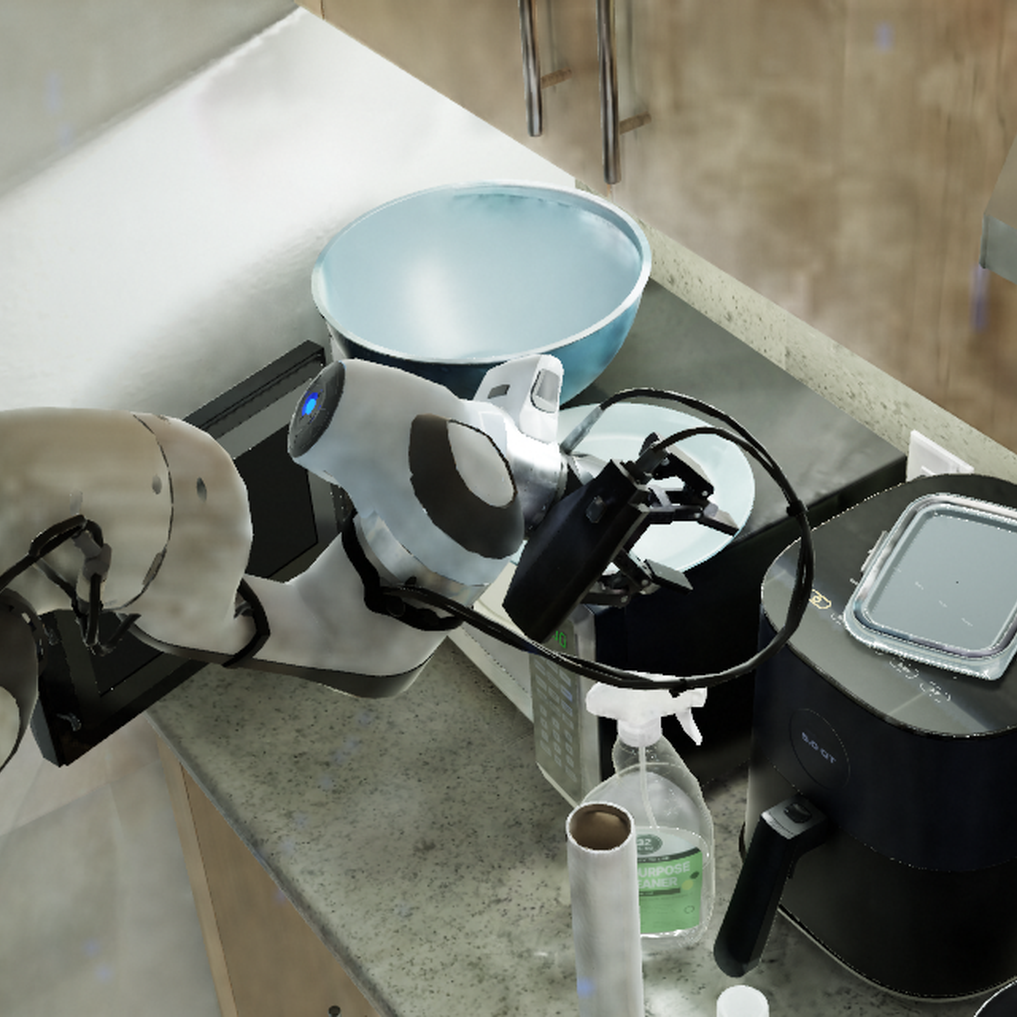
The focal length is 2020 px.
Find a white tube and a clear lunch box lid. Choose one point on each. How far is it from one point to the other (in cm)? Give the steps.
White tube: at (601, 903), depth ≈ 141.0 cm
Clear lunch box lid: at (897, 579), depth ≈ 153.8 cm
Offset across the image ≈ 32.5 cm
Depth offset = 153.8 - 141.0 = 12.8 cm
Straight-line distance = √(offset across the image² + depth offset²) = √(32.5² + 12.8²) = 34.9 cm
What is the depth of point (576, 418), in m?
1.737
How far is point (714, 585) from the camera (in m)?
1.631
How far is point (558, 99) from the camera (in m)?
1.459
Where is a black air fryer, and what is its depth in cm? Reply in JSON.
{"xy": [865, 742], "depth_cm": 146.5}
